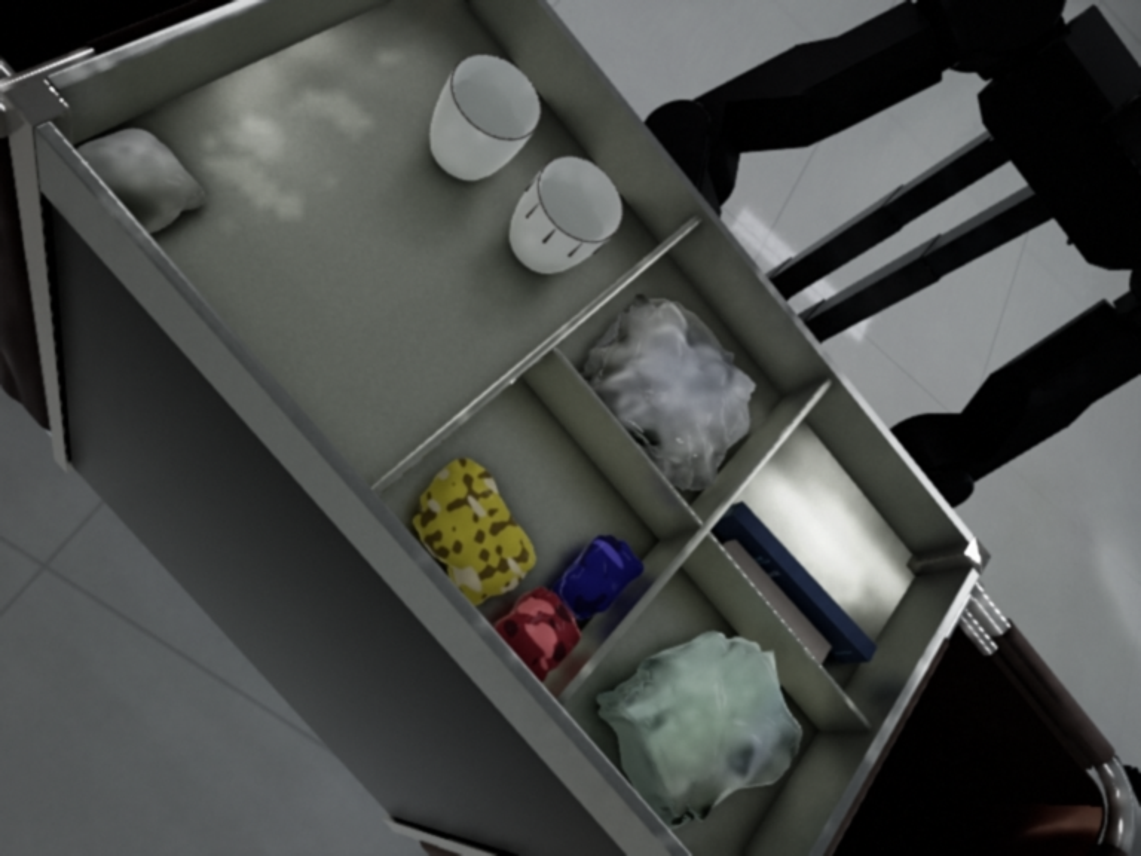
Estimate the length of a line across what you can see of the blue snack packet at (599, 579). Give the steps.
Real size ≈ 4.4 cm
Endpoints: (577, 557), (617, 597)
Apparent size = sqrt((617 - 577)^2 + (597 - 557)^2) = 57 px
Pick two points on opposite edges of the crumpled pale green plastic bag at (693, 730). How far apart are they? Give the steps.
Real size ≈ 14.3 cm
Endpoints: (621, 762), (781, 693)
Apparent size = sqrt((781 - 621)^2 + (762 - 693)^2) = 174 px
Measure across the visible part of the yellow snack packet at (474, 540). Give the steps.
Real size ≈ 10.1 cm
Endpoints: (436, 474), (505, 592)
Apparent size = sqrt((505 - 436)^2 + (592 - 474)^2) = 137 px
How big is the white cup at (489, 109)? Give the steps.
Real size ≈ 10.2 cm
Endpoints: (456, 176), (512, 64)
Apparent size = sqrt((512 - 456)^2 + (176 - 64)^2) = 125 px
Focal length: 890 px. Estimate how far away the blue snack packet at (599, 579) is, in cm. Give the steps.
Distance = focal length * real size / apparent size = 890 * 4.4 / 57 = 68.7 cm
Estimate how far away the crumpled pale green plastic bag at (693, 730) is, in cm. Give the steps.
Distance = focal length * real size / apparent size = 890 * 14.3 / 174 = 73.1 cm
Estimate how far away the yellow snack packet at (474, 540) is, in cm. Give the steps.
Distance = focal length * real size / apparent size = 890 * 10.1 / 137 = 65.6 cm
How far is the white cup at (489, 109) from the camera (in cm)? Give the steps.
Distance = focal length * real size / apparent size = 890 * 10.2 / 125 = 72.6 cm
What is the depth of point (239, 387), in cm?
59.6
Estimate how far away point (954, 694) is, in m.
0.94
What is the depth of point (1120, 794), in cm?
87.4
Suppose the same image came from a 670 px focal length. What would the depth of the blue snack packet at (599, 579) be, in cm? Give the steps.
Distance = focal length * real size / apparent size = 670 * 4.4 / 57 = 51.7 cm
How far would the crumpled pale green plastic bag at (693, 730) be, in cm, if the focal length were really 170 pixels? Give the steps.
Distance = focal length * real size / apparent size = 170 * 14.3 / 174 = 14.0 cm
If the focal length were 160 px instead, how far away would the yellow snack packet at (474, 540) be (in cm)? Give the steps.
Distance = focal length * real size / apparent size = 160 * 10.1 / 137 = 11.8 cm
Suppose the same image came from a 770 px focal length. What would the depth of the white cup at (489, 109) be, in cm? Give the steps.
Distance = focal length * real size / apparent size = 770 * 10.2 / 125 = 62.8 cm
